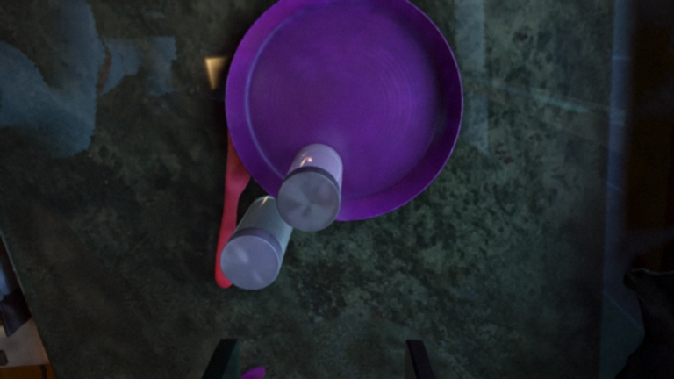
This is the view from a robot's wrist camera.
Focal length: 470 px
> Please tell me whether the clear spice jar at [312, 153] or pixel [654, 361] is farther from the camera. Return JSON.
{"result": "pixel [654, 361]"}
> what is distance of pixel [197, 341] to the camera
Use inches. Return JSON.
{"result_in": 18.1}
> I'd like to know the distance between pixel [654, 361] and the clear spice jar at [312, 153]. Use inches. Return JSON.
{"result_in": 14.2}
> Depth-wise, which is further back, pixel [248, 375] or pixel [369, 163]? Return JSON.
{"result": "pixel [248, 375]"}
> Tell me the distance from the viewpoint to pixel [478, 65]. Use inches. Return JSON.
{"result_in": 14.7}
